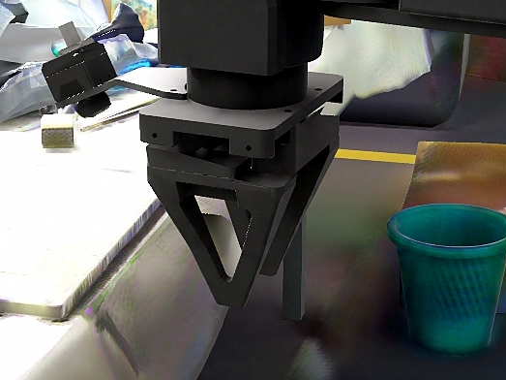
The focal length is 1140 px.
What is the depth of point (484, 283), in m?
2.237
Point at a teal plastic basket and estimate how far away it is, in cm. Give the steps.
Location: (457, 237)
Edges: (453, 203), (453, 355)
Size in pixels = 355 - 203 = 152 px
Actual size ~ 32.1 cm
Distance = focal length * actual size / size in pixels = 1140 * 32.1 / 152 = 240.8 cm
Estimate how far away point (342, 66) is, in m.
1.502
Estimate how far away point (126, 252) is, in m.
0.809
